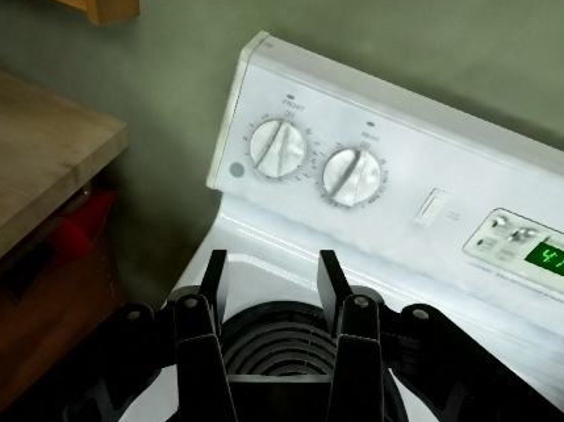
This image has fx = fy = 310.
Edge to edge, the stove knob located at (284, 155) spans 5.1 centimeters.
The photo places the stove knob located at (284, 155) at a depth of 28.3 centimeters.
